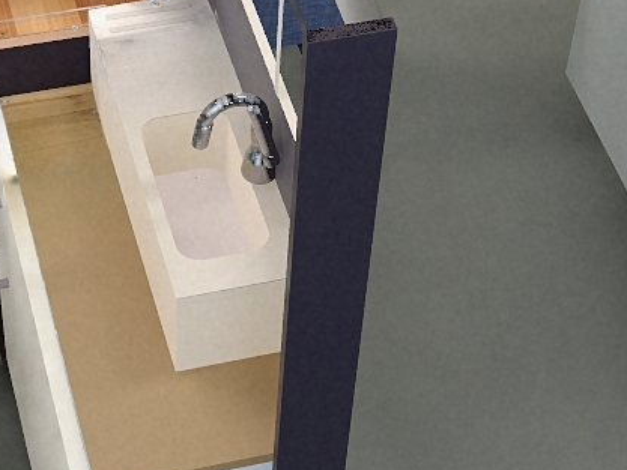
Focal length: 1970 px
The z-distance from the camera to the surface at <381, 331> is 2.26 meters.
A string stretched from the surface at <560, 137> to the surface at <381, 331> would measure 0.39 meters.
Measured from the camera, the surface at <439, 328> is 2.27 meters away.
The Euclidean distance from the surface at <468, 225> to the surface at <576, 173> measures 0.17 meters.
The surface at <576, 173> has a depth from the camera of 2.44 meters.
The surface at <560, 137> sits 2.48 meters from the camera.
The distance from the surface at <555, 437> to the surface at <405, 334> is 0.21 meters.
